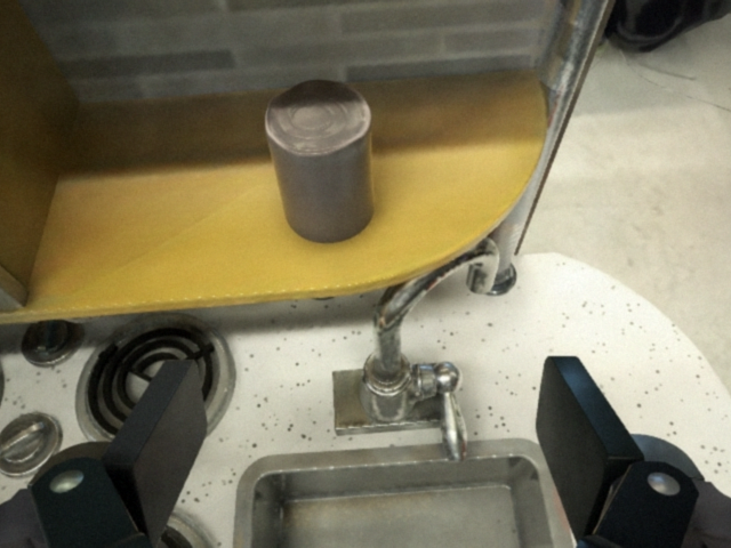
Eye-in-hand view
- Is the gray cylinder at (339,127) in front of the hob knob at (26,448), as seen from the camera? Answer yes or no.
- yes
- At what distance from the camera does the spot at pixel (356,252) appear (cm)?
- 26.4 cm
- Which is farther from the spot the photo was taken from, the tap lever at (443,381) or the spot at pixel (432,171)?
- the tap lever at (443,381)
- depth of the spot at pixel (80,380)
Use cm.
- 49.1 cm
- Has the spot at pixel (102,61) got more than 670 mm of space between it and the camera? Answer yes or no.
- no
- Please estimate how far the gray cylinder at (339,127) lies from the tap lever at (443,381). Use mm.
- 264 mm
